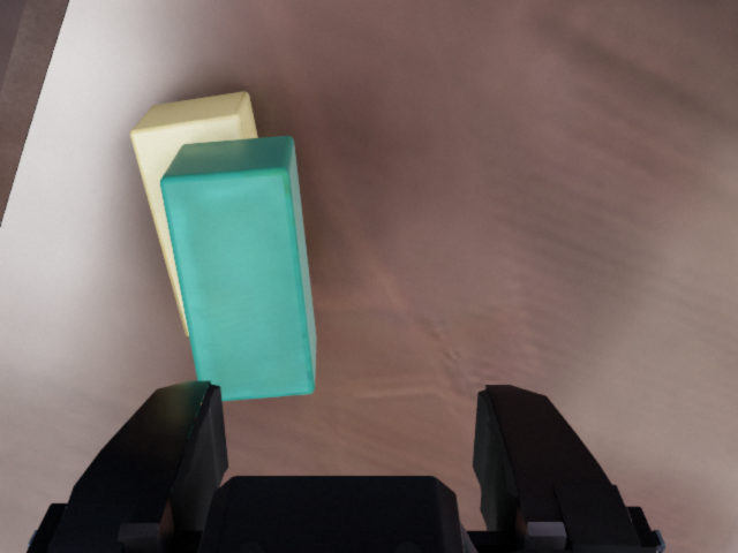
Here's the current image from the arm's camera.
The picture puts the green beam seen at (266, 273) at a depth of nineteen centimetres.
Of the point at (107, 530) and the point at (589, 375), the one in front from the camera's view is the point at (107, 530).
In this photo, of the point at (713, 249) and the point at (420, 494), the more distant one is the point at (713, 249).
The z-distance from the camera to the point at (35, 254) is twenty-five centimetres.
